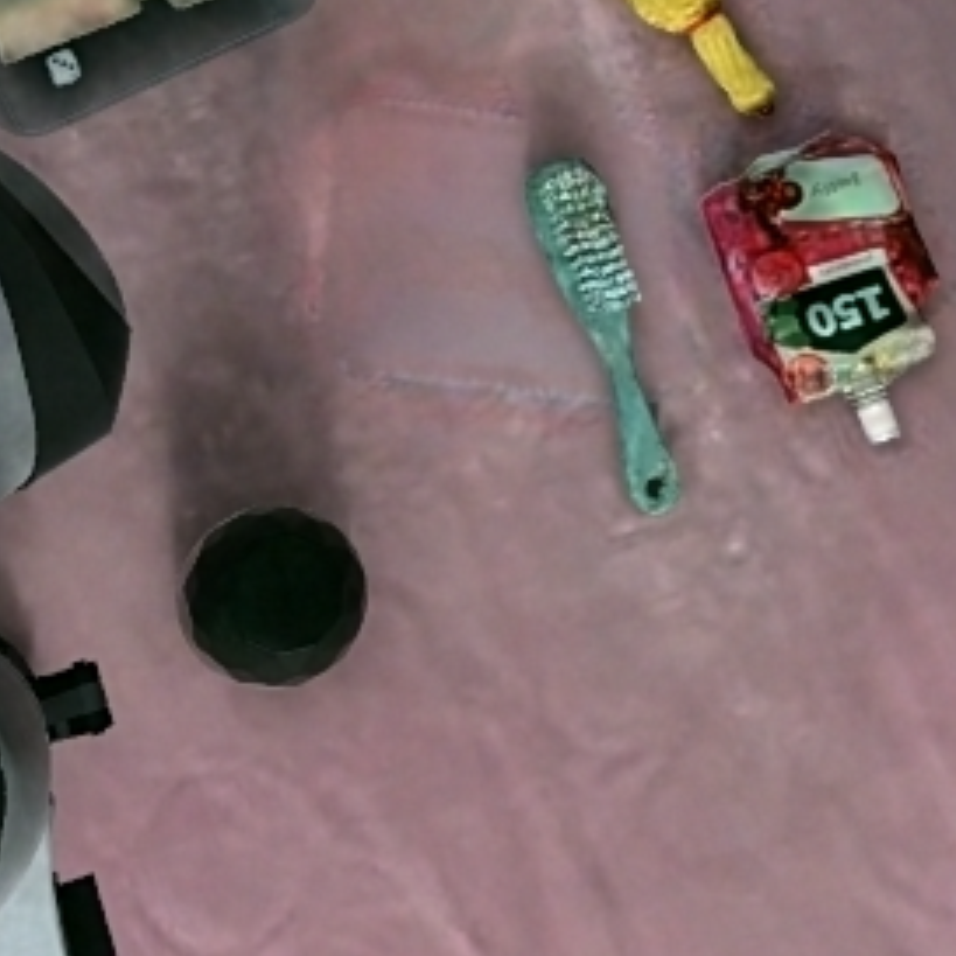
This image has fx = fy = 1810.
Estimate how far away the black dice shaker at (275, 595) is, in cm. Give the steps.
Actual size ≈ 7.7 cm
Endpoints: (186, 640), (356, 555)
Size in the image = sqrt((356 - 186)^2 + (640 - 555)^2) = 190 px
Distance from the camera = focal length * actual size / size in the image = 1810 * 7.7 / 190 = 73.4 cm
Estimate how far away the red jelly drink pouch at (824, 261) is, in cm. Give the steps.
Actual size ≈ 12.2 cm
Endpoints: (785, 151), (874, 402)
Size in the image = sqrt((874 - 785)^2 + (402 - 151)^2) = 266 px
Distance from the camera = focal length * actual size / size in the image = 1810 * 12.2 / 266 = 83.0 cm
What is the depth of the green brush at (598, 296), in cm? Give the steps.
Actual size ≈ 16.4 cm
Endpoints: (553, 161), (668, 507)
Size in the image = sqrt((668 - 553)^2 + (507 - 161)^2) = 365 px
Distance from the camera = focal length * actual size / size in the image = 1810 * 16.4 / 365 = 81.3 cm
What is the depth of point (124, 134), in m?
0.785
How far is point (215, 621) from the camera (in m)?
0.698
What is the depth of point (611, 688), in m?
0.796
